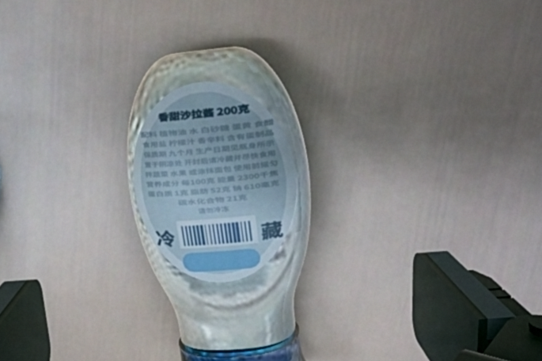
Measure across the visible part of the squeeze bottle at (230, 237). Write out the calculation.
Physical size ~ 6.5 cm
Edge pixels: (144, 249), (309, 228)
Apparent size = sqrt((309 - 144)**2 + (249 - 228)**2) = 166 px
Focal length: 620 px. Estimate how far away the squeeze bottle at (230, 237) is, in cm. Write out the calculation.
Distance = focal length * physical size / apparent size = 620 * 6.5 / 166 = 24.3 cm
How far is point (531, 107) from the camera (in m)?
0.27
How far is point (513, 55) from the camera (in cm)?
26.1
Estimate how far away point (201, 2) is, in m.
0.25
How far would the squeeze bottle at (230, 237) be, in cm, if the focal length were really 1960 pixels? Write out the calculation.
Distance = focal length * physical size / apparent size = 1960 * 6.5 / 166 = 76.7 cm
